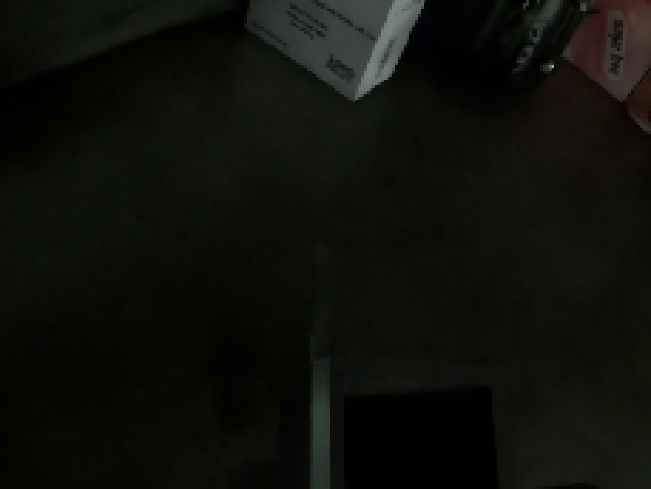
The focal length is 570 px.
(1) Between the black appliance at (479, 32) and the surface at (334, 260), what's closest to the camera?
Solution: I'd say the surface at (334, 260).
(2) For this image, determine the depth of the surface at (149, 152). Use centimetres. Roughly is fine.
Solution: Roughly 44 centimetres.
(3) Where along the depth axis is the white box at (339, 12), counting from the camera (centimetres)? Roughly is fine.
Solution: Around 48 centimetres.
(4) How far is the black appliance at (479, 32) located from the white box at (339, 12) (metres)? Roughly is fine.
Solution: My estimate is 0.14 metres.
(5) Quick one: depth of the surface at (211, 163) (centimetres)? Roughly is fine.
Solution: Approximately 45 centimetres.
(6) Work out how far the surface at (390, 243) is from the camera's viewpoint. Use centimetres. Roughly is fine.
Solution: Estimated at 45 centimetres.
